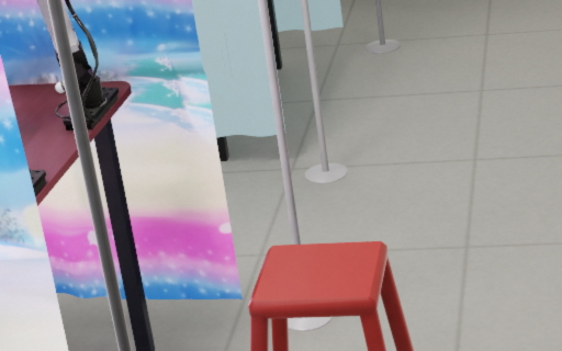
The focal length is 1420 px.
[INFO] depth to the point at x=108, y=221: 3.68 m
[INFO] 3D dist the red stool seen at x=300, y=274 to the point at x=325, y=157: 1.57 m
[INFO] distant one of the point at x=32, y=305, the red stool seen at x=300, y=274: the red stool seen at x=300, y=274
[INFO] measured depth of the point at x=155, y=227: 3.65 m
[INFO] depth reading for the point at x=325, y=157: 4.59 m
